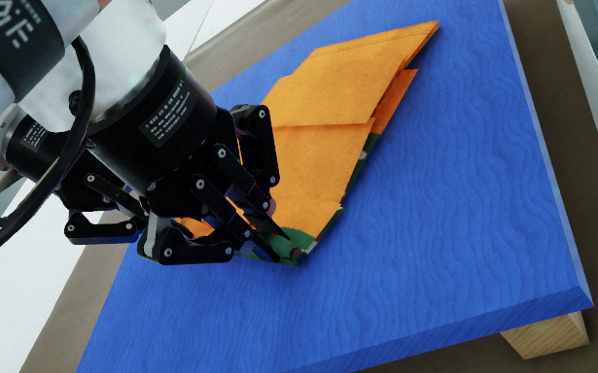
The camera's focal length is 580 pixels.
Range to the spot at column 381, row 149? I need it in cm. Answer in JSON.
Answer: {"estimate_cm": 45.2}
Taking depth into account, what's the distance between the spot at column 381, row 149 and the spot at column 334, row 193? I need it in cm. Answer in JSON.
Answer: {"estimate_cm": 5.3}
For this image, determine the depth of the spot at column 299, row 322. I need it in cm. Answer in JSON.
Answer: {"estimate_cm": 38.4}
